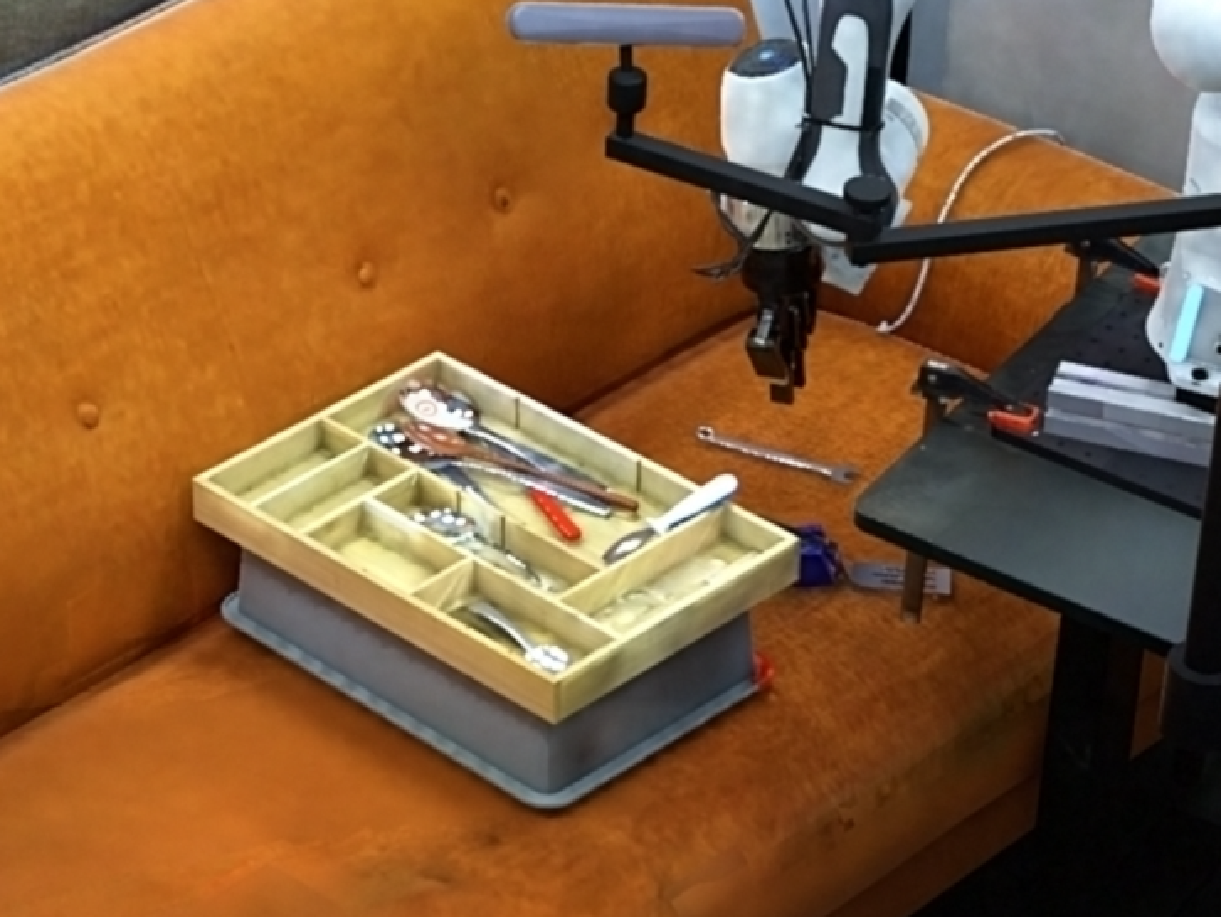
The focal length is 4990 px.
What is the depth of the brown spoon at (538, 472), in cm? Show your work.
Real span ≈ 23.2 cm
Opposite edges: (402, 427), (638, 506)
Apparent span = √((638 - 402)² + (506 - 427)²) = 249 px
Distance from the camera = focal length × real span / apparent span = 4990 × 23.2 / 249 = 464.9 cm
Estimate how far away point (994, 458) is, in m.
4.132
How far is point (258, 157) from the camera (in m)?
4.493
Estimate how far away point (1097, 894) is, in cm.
453.6
